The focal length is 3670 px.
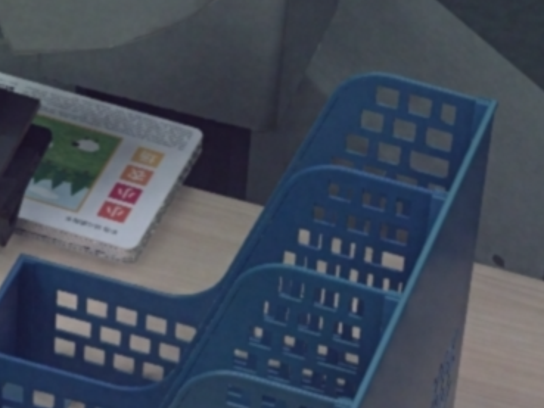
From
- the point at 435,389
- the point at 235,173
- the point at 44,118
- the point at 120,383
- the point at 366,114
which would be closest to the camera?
the point at 435,389

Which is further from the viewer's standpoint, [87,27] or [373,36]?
[373,36]

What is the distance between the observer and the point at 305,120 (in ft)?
8.603

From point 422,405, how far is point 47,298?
26.7cm

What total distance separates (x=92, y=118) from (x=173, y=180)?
0.075m

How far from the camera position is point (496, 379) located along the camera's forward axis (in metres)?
2.130

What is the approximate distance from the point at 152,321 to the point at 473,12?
1.388 meters

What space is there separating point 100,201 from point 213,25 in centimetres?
18.2

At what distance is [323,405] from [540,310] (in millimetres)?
504

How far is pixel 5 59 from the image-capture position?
274.3 cm

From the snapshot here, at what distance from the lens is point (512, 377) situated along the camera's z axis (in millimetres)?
2132

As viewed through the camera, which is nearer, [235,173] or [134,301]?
[134,301]

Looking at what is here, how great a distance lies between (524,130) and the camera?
8.943 ft

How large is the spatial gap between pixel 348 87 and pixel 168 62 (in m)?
0.476

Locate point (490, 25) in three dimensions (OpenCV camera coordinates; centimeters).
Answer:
(20.7, -16.9, 347.2)

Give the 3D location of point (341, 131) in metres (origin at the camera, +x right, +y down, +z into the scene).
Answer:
(0.036, -0.038, 1.920)

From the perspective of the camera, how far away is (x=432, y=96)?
1.885 metres

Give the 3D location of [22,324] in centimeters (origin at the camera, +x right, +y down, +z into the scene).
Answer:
(-14.1, 6.8, 207.5)

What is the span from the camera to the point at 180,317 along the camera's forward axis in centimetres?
203.6

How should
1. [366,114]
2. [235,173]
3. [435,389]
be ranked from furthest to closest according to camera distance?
[366,114] → [235,173] → [435,389]

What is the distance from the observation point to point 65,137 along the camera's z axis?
225.1 cm

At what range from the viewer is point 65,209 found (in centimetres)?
219.8
